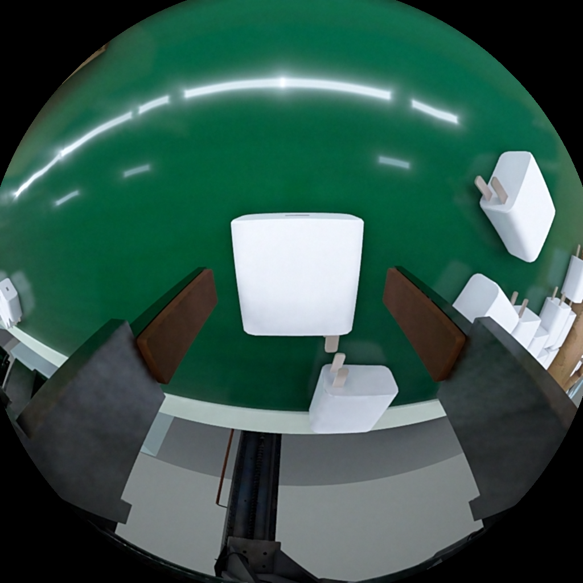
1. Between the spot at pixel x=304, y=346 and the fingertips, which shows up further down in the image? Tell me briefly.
In the image, the spot at pixel x=304, y=346 appears further down.
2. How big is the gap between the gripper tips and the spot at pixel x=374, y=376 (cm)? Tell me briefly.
Roughly 9.0 centimeters.
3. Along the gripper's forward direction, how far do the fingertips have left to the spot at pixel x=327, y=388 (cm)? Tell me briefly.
The spot at pixel x=327, y=388: 0.5 centimeters.
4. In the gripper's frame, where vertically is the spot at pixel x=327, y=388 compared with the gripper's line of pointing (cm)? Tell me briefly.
Roughly 6.9 centimeters down.
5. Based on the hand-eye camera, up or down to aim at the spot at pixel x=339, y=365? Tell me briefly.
Down, toward the spot at pixel x=339, y=365.
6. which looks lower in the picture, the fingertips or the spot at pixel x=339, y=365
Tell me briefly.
The spot at pixel x=339, y=365 is lower in the picture.
